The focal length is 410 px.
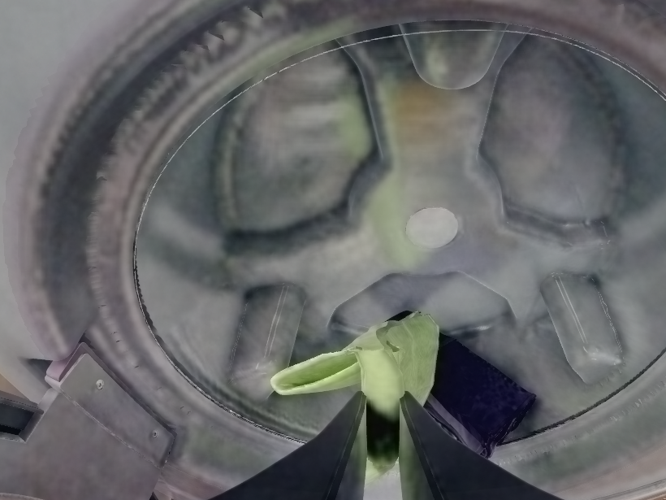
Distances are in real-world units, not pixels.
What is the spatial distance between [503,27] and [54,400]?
0.592 ft

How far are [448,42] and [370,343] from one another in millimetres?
85

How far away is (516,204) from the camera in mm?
203

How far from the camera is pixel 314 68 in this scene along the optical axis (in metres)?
0.17

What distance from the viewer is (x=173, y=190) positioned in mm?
151

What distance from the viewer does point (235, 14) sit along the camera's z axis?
0.222 ft

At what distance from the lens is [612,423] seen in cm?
17.4

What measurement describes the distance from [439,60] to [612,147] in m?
0.14

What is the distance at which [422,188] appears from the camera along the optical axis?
18.4 cm

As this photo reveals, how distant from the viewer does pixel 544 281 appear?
0.22 metres

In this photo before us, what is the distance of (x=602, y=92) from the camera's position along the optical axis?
153 millimetres

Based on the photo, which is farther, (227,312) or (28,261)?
(227,312)

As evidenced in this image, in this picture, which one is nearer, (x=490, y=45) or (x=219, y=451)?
(x=490, y=45)

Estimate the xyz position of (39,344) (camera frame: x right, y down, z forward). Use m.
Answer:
(-0.098, 0.031, 0.111)

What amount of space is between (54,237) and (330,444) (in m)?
0.08

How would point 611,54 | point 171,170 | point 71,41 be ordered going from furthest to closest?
point 171,170 → point 611,54 → point 71,41

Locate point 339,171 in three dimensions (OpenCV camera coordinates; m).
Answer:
(0.003, -0.038, 0.201)

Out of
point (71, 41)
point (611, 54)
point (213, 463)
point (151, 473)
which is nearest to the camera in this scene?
point (71, 41)

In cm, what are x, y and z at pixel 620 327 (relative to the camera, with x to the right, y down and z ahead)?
(15.3, 4.3, 18.1)

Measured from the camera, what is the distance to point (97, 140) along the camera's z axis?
3.07 inches

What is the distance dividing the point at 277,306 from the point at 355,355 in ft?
0.38

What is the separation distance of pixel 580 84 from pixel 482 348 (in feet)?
0.58

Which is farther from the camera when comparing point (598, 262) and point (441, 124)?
point (598, 262)
